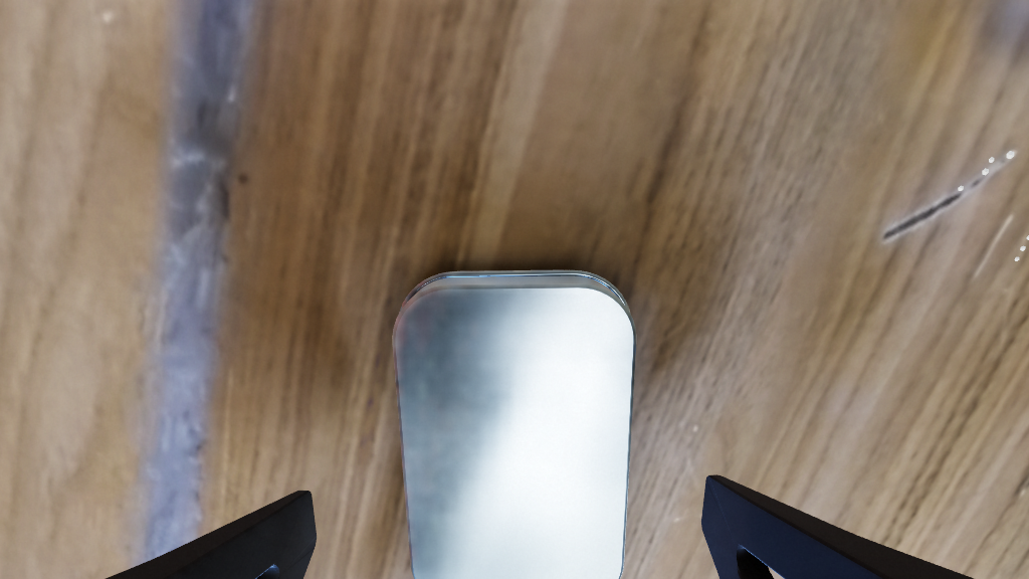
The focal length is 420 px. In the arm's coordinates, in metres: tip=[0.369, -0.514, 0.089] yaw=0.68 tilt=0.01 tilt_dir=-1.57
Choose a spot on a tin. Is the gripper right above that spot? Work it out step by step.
Tin: at (525, 370)
Where the gripper would land: (510, 467)
Error right in the image ~ 0.004 m
Error up in the image ~ 0.027 m
Image right, in the arm's axes = (cos(yaw), sin(yaw)) = (cos(0.68), sin(0.68)) = (0.778, 0.629)
Image up, in the arm's axes = (-sin(yaw), cos(yaw)) = (-0.629, 0.778)
Move = error right * image right + error up * image up = 0.004 * (0.778, 0.629) + 0.027 * (-0.629, 0.778) = (-0.014, 0.024) m
New position = tip + move = (0.369, -0.514) + (-0.014, 0.024) = (0.355, -0.490) m
Length of the move = sqrt((-0.014)**2 + 0.024**2) = 0.028 m
Lined up (within 0.02 m)? 0.028 >= 0.02, so no
